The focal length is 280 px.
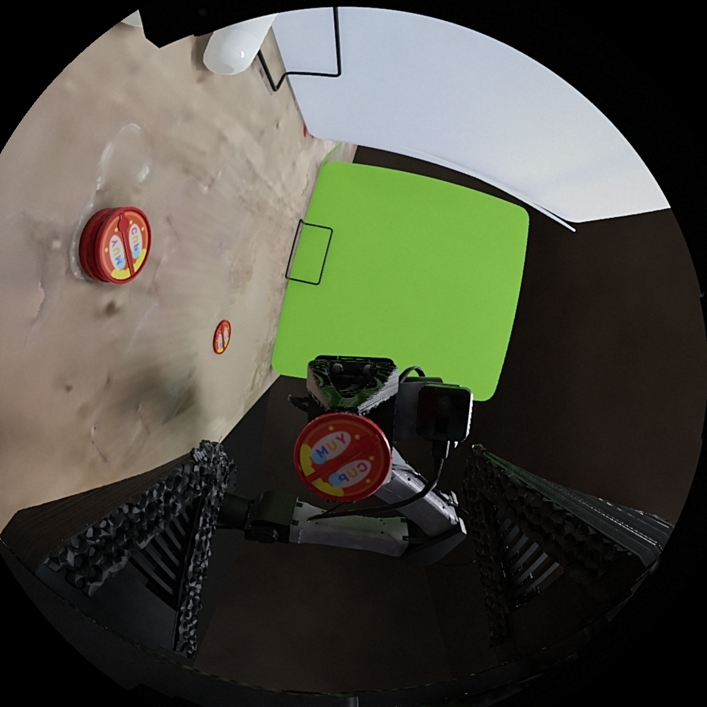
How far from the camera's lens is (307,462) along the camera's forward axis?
13.6 cm

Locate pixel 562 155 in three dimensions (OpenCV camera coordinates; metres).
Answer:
(0.319, -0.302, 0.265)

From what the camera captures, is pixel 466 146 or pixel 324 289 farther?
pixel 324 289

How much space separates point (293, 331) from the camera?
0.70 metres

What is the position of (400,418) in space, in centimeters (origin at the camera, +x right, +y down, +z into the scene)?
(4.1, 5.7, 23.7)

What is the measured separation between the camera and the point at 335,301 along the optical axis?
2.274ft

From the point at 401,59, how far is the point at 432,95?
76 millimetres

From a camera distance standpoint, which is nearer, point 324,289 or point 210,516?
point 210,516

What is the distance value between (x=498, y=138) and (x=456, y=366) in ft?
1.84

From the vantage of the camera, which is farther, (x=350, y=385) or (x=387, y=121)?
(x=387, y=121)

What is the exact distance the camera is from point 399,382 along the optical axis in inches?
11.26

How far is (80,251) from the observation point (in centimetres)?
10.2

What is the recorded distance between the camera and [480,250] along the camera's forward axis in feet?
2.23

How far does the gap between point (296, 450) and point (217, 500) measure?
5.6 centimetres

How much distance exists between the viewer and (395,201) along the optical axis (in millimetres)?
660

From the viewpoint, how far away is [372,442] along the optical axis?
0.13 metres

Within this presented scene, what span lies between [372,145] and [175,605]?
648 mm
